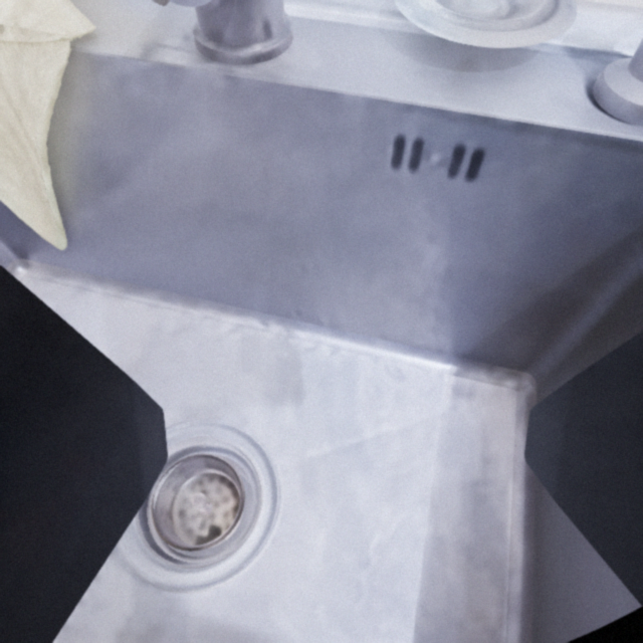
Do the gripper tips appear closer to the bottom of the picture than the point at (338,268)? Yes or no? yes
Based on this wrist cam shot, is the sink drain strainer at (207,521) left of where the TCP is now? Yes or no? yes
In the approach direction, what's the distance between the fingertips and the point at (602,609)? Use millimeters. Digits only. 88
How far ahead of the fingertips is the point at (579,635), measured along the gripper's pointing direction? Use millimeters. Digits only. 95
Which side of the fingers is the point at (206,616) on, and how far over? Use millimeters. left: 76
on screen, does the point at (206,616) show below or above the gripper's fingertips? below
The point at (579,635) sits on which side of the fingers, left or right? right
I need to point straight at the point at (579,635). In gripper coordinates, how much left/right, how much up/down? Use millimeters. right: 119, then down: 160
